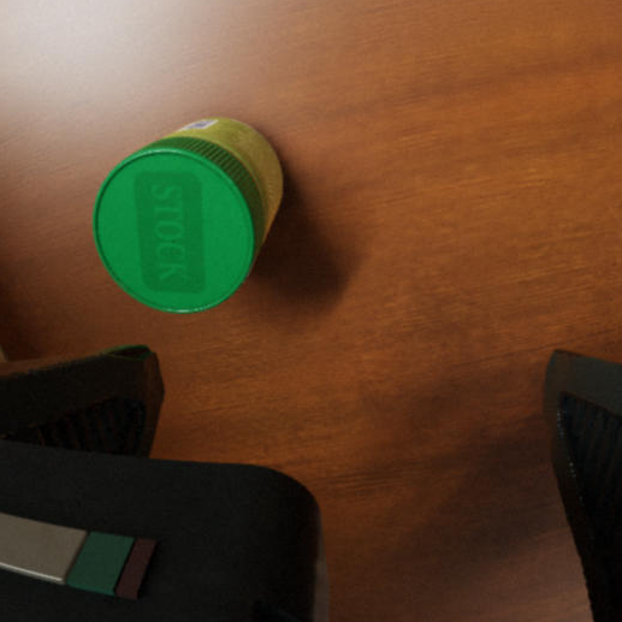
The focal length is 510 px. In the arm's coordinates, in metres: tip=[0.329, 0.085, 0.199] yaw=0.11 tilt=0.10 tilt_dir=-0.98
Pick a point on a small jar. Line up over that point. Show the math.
Small jar: pixel (264, 164)
Spot straight below the gripper: (348, 196)
Offset right in the image ≈ -0.036 m
Offset up in the image ≈ 0.026 m
Image right, in the arm's axes = (cos(yaw), sin(yaw)) = (cos(0.11), sin(0.11)) = (0.994, 0.110)
Image up, in the arm's axes = (-sin(yaw), cos(yaw)) = (-0.110, 0.994)
Move = offset right × image right + offset up × image up = -0.036 × (0.994, 0.110) + 0.026 × (-0.110, 0.994) = (-0.039, 0.022) m
Target = tip + move = (0.329, 0.085) + (-0.039, 0.022) = (0.290, 0.107) m
Length of the move = √((-0.039)² + 0.022²) = 0.045 m
Lined up before moving (within 0.02 m)? 0.045 ≥ 0.02, so no
